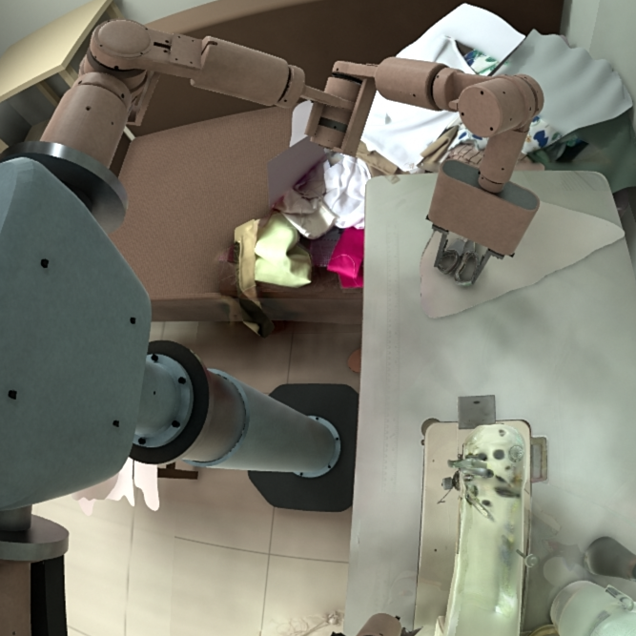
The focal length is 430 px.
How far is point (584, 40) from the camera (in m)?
1.02
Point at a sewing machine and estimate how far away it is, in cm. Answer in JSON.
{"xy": [482, 541], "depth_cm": 40.3}
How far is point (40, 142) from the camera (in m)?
0.34
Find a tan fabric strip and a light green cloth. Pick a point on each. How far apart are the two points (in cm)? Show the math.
Tan fabric strip: pixel (244, 265), depth ~ 132.4 cm
Light green cloth: pixel (280, 255), depth ~ 120.0 cm
Offset across the image ~ 12.1 cm
Depth offset = 132.4 - 120.0 = 12.4 cm
Straight-line distance = sqrt(offset across the image**2 + depth offset**2) = sqrt(12.1**2 + 12.4**2) = 17.3 cm
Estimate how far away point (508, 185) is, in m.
0.55
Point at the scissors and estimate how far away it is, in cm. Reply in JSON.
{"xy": [461, 250], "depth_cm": 76.7}
